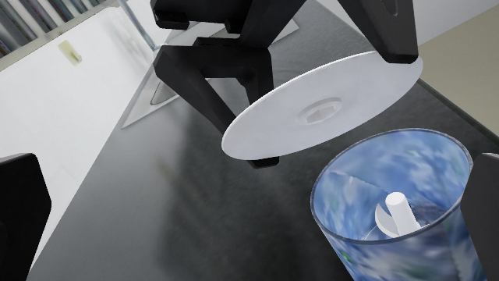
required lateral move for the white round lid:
right
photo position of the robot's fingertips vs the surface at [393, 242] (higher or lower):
higher
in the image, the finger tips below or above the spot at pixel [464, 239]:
above
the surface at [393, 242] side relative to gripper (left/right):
right
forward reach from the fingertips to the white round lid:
6.0 centimeters
